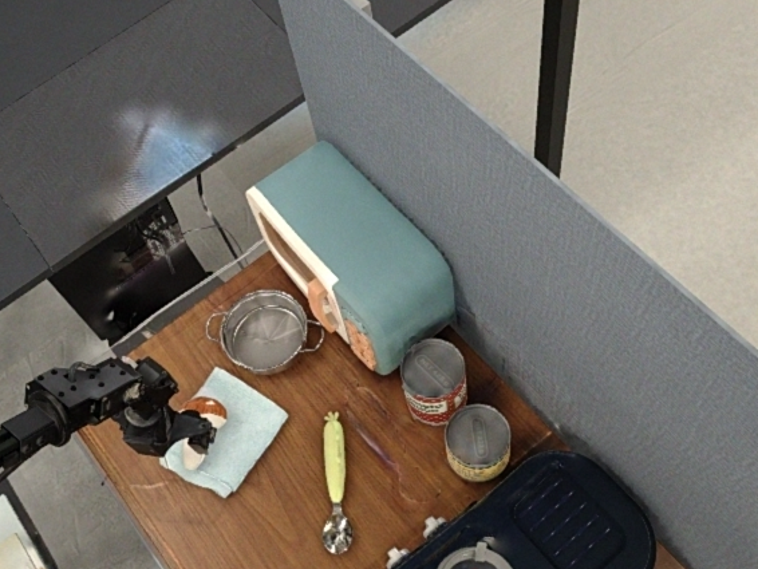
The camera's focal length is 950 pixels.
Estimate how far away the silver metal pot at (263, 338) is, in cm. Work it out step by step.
Actual size ≈ 10.1 cm
Edges: (233, 362), (295, 300)
Apparent size = √((295 − 233)² + (362 − 300)²) = 88 px
Depth = focal length × actual size / apparent size = 950 × 10.1 / 88 = 109.0 cm
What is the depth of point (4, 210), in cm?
118.4
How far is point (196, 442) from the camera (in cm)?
92.8
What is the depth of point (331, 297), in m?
0.993
